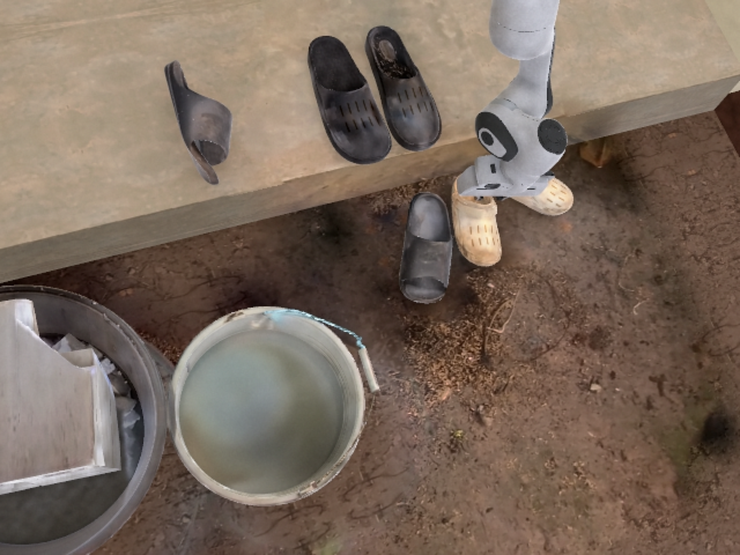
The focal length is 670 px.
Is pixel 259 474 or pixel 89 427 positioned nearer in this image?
pixel 89 427

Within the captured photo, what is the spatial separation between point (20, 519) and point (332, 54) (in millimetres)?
1036

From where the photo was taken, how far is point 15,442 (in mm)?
878

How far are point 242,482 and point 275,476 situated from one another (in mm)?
56

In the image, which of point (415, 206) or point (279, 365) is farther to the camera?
point (415, 206)

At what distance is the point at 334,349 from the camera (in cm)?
116.4

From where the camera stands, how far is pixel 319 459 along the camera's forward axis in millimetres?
1164

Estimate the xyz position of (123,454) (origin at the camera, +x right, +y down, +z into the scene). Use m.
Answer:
(-0.413, 0.297, 1.122)

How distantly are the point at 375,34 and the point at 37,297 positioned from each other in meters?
0.883

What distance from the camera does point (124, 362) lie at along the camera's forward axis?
1111 millimetres

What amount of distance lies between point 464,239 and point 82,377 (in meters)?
0.863

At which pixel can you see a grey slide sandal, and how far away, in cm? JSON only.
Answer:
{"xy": [206, 127], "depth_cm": 119.3}

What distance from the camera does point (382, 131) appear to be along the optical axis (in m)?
1.354

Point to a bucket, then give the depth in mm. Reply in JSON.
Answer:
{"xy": [248, 414], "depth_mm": 1159}

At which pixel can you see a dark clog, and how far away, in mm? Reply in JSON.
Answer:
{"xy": [363, 133], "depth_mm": 1336}

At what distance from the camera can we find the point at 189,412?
44.76 inches

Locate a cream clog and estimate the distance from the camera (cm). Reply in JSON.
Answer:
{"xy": [473, 241], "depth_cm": 148.5}

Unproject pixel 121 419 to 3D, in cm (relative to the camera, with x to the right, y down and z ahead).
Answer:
(-42.1, 24.0, 113.7)

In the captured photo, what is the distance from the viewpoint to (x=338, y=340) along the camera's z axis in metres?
1.149

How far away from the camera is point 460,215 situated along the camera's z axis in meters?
1.501

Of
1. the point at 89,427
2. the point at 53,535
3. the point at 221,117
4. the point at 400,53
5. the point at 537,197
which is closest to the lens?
the point at 89,427
